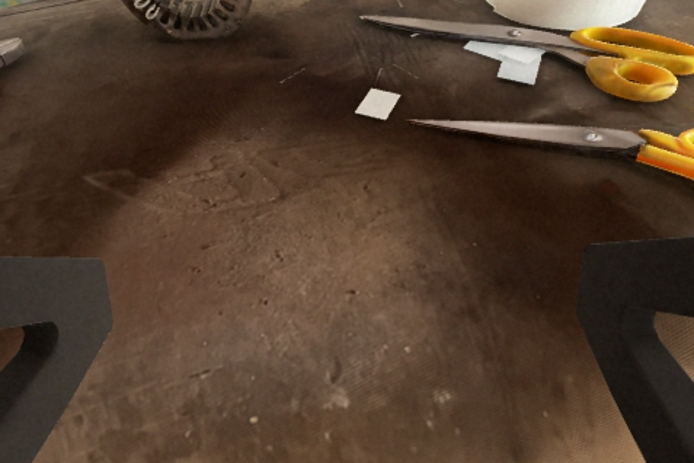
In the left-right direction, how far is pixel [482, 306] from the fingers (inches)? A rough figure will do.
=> right by 2 inches
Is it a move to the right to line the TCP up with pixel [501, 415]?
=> yes
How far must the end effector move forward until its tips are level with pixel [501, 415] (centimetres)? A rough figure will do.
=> about 10 centimetres
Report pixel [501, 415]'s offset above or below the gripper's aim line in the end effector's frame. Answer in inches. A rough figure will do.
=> down by 4 inches
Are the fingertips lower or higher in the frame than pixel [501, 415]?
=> higher
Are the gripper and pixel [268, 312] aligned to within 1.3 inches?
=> no
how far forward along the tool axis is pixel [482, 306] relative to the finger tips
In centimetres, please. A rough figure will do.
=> about 12 centimetres
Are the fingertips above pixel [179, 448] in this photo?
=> yes
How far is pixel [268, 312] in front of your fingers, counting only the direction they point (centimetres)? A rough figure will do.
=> about 11 centimetres
